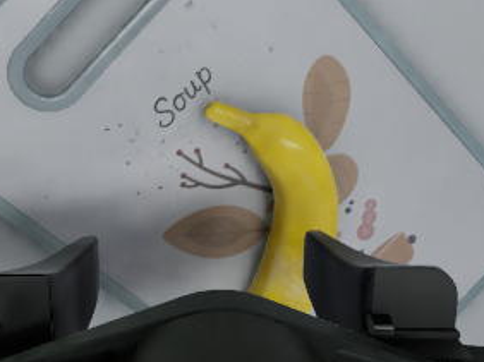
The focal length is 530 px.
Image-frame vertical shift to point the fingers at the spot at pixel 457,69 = up
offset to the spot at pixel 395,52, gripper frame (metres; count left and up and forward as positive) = -0.117, 0.075, 0.118
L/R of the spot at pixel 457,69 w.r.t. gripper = right
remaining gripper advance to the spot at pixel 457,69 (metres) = 0.141
